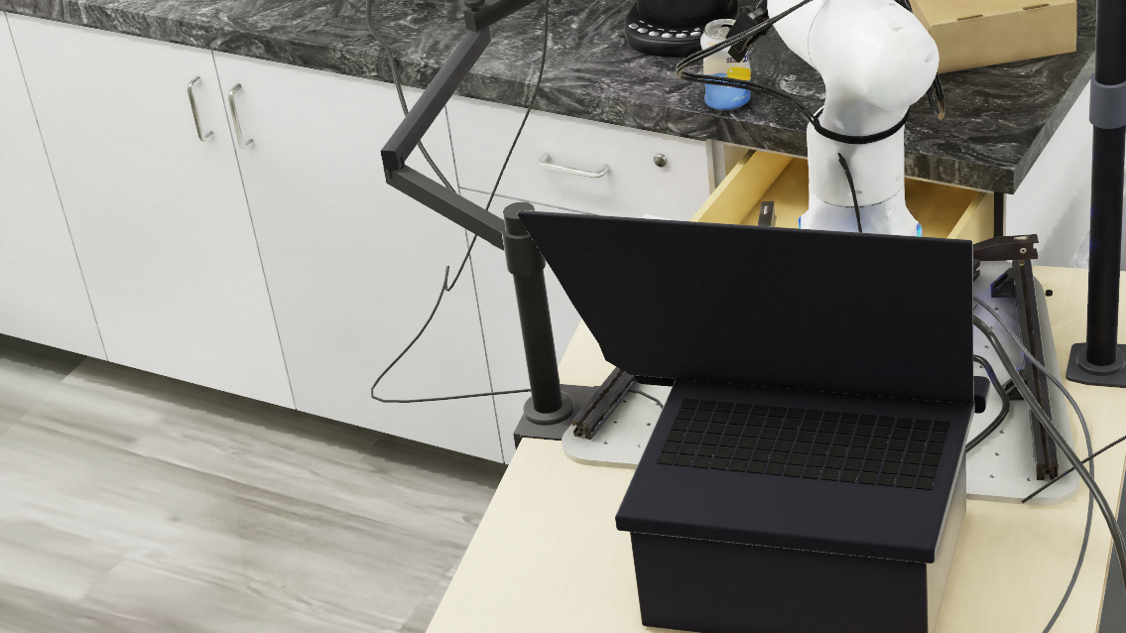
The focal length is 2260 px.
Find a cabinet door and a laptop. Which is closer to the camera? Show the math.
Cabinet door: at (128, 149), depth ~ 381.5 cm
Laptop: at (769, 440), depth ~ 231.8 cm
Compare the depths: 231.8 < 381.5
Closer to the camera: laptop
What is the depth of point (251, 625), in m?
3.74
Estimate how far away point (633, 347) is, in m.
2.41
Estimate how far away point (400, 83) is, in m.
3.44
